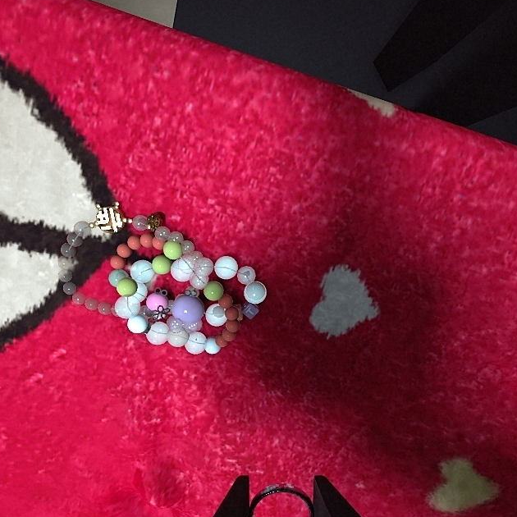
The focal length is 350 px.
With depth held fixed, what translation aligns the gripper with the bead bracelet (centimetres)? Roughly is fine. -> left: 7, up: 8
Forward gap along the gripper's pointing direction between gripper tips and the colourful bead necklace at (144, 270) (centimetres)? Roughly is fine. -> 5
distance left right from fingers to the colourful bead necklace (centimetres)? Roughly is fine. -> left: 5
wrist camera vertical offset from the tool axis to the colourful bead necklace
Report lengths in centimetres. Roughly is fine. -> up: 6
